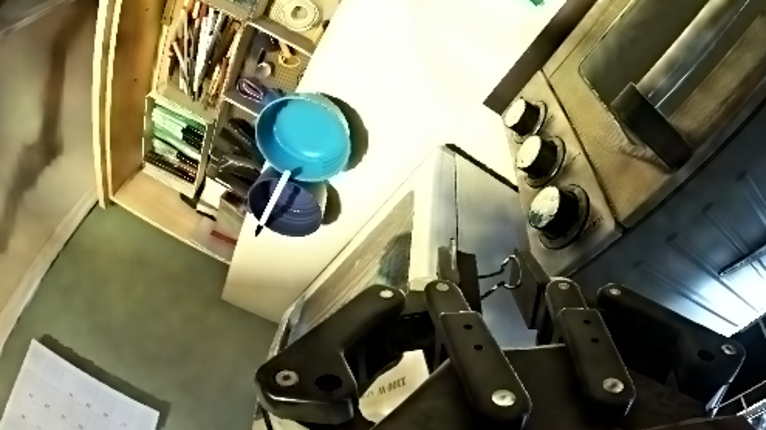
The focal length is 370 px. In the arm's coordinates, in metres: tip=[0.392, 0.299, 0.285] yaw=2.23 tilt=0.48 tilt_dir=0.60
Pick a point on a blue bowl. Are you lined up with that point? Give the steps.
Blue bowl: pixel (313, 141)
Spot straight below the gripper: (458, 54)
Gap right in the picture ≈ -0.170 m
Gap up in the picture ≈ -0.123 m
Picture right, in the arm's axes = (cos(yaw), sin(yaw)) = (cos(2.23), sin(2.23)) = (-0.612, 0.790)
Picture up, in the arm's axes = (-sin(yaw), cos(yaw)) = (-0.790, -0.612)
Move = gap right × picture right + gap up × picture up = -0.170 × (-0.612, 0.790) + (-0.123) × (-0.790, -0.612) = (0.201, -0.059) m
Goal = tip + move = (0.392, 0.299) + (0.201, -0.059) = (0.593, 0.240) m
Length of the move = √(0.201² + (-0.059)²) = 0.209 m
Lined up (within 0.02 m)? 0.209 ≥ 0.02, so no
